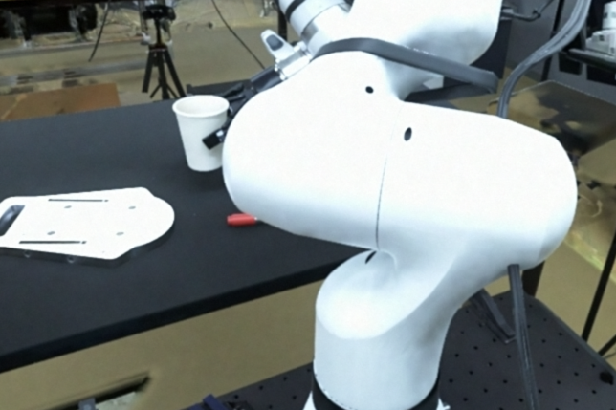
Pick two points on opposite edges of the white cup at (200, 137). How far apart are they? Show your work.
Actual size ~ 13.0 cm
Opposite edges: (200, 95), (200, 170)
Size in the image = 170 - 95 = 75 px
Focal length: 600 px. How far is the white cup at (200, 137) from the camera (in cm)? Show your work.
Distance from the camera = focal length * actual size / size in the image = 600 * 13.0 / 75 = 104.0 cm
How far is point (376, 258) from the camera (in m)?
0.49
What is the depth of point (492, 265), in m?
0.40
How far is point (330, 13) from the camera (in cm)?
90.7
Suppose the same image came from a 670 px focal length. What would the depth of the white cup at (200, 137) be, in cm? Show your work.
Distance from the camera = focal length * actual size / size in the image = 670 * 13.0 / 75 = 116.1 cm
